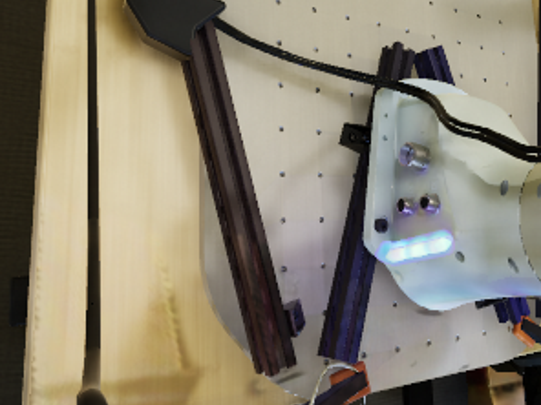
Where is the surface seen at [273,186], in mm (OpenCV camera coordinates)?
(4, -14, 546)

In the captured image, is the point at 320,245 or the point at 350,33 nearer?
the point at 320,245

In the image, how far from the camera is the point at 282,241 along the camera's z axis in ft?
1.792

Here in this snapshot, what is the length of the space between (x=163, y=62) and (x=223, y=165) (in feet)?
0.331

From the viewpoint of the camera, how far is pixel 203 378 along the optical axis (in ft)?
1.688

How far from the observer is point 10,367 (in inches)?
45.62

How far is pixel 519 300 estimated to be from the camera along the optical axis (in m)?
0.653

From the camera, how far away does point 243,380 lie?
531 mm

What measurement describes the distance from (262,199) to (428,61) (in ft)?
0.775

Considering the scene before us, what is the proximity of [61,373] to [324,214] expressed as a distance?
0.236 metres

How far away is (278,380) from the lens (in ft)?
1.754

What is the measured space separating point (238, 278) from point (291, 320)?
0.054 meters

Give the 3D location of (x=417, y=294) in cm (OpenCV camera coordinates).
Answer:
(13.3, 8.2, 56.6)

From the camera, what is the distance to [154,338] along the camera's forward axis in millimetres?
498

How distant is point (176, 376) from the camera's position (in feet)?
1.655

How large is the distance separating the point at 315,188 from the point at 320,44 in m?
0.139

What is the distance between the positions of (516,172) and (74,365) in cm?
34.9

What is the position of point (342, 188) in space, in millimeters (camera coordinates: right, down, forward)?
(68, -13, 582)

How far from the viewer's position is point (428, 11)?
0.661m
